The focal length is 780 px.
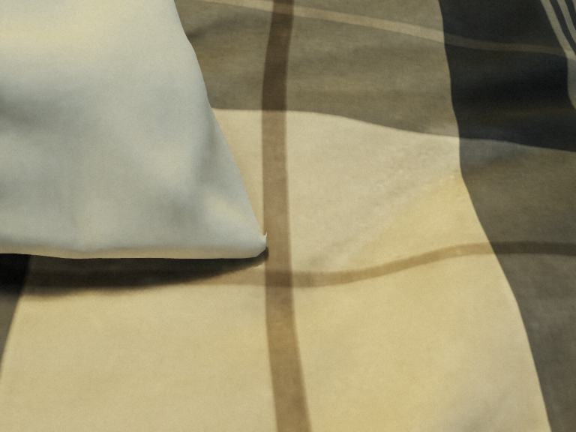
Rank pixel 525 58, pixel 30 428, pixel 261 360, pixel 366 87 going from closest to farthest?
1. pixel 30 428
2. pixel 261 360
3. pixel 366 87
4. pixel 525 58

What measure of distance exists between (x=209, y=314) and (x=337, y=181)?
7.6cm

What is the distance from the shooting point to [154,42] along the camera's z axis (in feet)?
0.78

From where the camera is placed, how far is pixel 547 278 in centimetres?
24.9

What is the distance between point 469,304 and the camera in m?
0.24

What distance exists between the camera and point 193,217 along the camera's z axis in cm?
23.2

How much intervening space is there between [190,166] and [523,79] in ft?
0.61

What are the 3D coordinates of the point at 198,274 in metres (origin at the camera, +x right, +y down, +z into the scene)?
(-0.028, 0.018, 0.244)

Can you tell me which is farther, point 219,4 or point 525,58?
point 525,58

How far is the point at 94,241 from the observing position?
0.23 metres

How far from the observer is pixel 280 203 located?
270 mm

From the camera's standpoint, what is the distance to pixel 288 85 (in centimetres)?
30.9

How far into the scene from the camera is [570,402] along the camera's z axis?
0.726 feet

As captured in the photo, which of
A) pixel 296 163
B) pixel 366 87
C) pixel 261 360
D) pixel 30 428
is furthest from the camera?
pixel 366 87

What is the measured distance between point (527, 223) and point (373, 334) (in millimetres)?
77

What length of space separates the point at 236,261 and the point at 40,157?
0.07 meters

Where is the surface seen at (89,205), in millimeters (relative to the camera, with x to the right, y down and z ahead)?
(-57, -3, 225)

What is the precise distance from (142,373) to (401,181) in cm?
12.6

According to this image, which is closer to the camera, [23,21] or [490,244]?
[23,21]

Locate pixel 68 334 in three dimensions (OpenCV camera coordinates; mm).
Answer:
(-62, 33, 222)

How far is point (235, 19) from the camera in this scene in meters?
0.33

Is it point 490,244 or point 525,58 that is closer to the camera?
point 490,244

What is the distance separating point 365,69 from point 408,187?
0.07 m
